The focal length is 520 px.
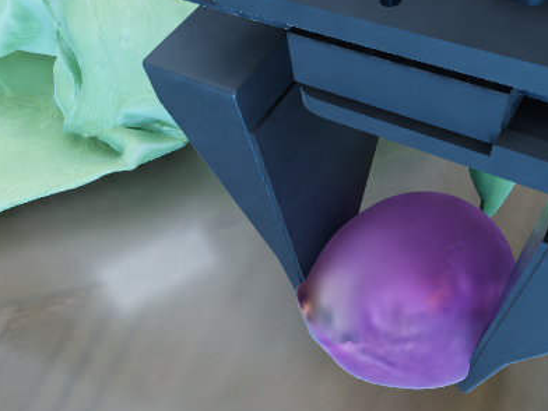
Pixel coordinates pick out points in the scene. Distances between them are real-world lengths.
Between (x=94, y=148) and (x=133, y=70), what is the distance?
4.7cm

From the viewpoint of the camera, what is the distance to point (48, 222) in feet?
0.719

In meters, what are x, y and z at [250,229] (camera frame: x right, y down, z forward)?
(-0.009, 0.010, 0.204)

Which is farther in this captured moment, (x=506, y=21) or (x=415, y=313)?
(x=415, y=313)

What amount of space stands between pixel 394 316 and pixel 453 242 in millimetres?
21

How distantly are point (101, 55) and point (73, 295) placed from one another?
0.088 meters

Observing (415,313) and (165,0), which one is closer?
(415,313)

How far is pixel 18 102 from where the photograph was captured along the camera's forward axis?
0.836ft

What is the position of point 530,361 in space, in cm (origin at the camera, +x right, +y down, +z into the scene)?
(8.5, 5.2, 16.1)

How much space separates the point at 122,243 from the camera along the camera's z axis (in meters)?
0.209

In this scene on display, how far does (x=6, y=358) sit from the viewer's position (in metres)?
0.188

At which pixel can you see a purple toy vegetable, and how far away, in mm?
(392,292), 104 mm

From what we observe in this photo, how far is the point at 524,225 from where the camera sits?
0.619ft

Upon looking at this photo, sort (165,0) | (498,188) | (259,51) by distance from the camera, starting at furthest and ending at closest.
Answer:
(165,0)
(498,188)
(259,51)

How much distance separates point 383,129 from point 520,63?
0.021 meters

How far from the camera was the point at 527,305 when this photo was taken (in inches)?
3.12

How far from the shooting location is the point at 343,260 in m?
0.120

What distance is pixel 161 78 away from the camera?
93mm
